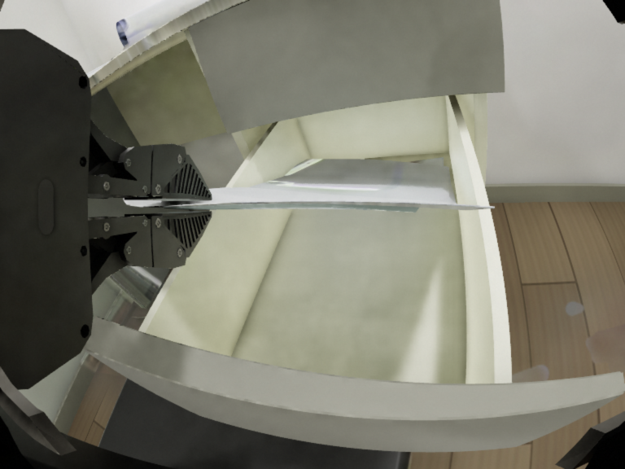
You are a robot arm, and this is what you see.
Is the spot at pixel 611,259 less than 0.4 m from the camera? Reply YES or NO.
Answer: NO
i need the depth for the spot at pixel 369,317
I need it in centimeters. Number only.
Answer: 31.5
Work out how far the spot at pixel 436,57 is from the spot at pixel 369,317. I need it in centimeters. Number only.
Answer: 27.1
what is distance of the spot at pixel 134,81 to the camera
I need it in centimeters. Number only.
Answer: 87.4
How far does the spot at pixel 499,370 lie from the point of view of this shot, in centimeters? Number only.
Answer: 12.9
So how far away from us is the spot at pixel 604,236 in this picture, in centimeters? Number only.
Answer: 71.3
